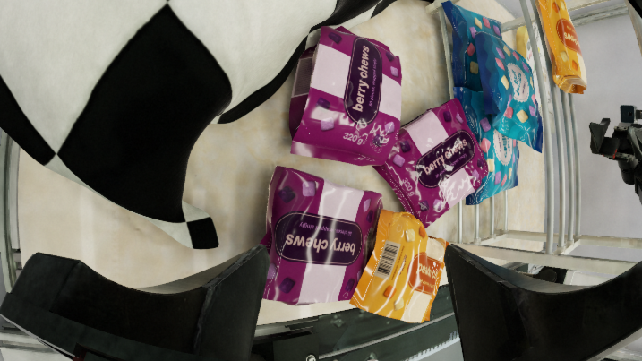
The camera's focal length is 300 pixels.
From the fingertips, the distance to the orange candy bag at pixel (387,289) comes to 22.6 centimetres.
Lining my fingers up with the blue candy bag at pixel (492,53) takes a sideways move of 22.5 centimetres right.
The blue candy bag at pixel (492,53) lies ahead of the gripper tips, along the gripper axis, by 37.7 centimetres.
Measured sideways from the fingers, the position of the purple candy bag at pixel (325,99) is 3.1 centimetres left.
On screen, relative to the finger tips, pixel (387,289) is lower.
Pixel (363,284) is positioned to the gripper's right.
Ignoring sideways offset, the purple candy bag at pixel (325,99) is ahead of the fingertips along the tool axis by 20.2 centimetres.
